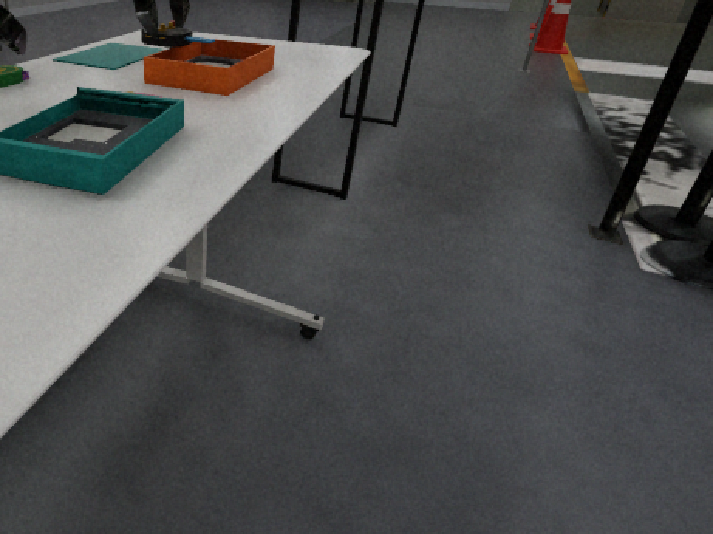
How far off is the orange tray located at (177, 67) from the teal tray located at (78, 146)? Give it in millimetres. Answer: 320mm
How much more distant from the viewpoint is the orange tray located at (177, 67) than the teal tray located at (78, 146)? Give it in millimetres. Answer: 255mm
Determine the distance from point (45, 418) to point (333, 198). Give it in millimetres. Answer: 1501mm
